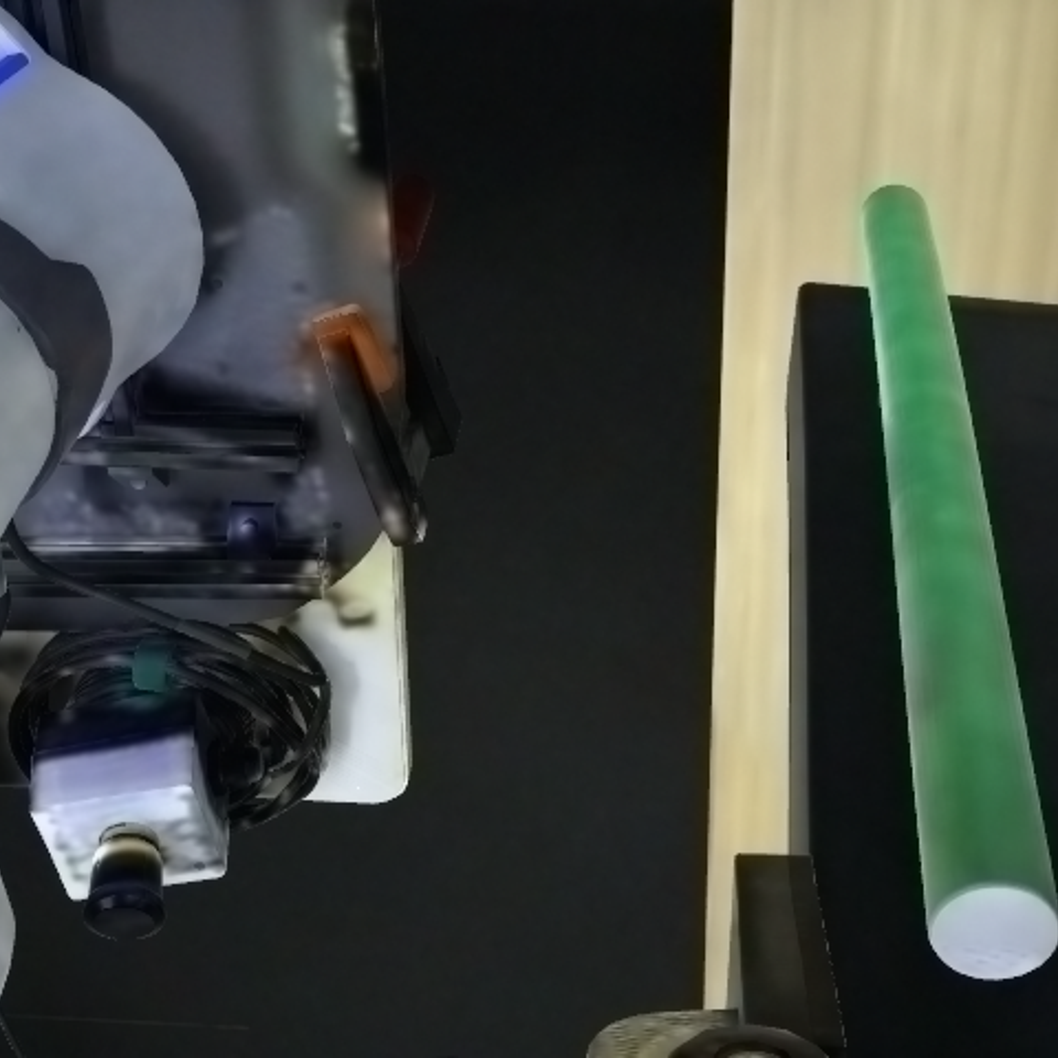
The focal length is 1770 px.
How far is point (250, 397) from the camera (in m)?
0.80
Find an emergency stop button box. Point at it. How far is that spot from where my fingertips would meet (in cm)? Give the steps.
Where the fingertips would meet: pixel (1035, 960), depth ≈ 16.6 cm
Emergency stop button box: pixel (93, 772), depth ≈ 81.8 cm
Forward = object depth - fingertip depth = 81.8 - 16.6 = 65.2 cm
Right of the fingertips ≈ -30.4 cm
Down from the fingertips ≈ 7.2 cm
Straight-line distance = √(forward² + right² + down²) = √(65.2² + (-30.4)² + 7.2²) = 72.3 cm
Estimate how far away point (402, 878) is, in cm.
198.3
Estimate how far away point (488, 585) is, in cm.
177.0
